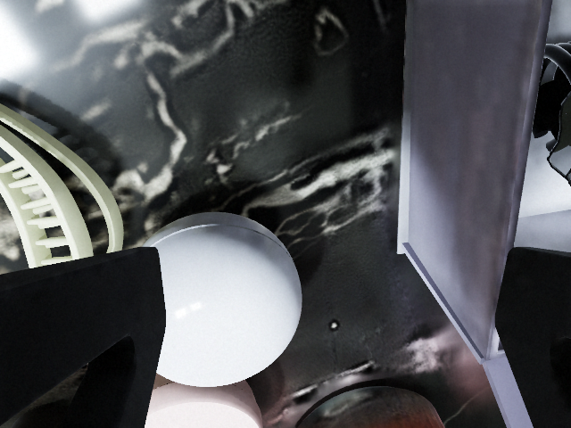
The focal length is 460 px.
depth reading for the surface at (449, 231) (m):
0.123
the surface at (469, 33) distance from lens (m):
0.096
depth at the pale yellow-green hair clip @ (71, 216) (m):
0.114
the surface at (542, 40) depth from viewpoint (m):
0.076
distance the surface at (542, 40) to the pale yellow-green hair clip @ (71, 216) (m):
0.107
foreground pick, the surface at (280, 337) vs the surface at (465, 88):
surface at (465, 88)
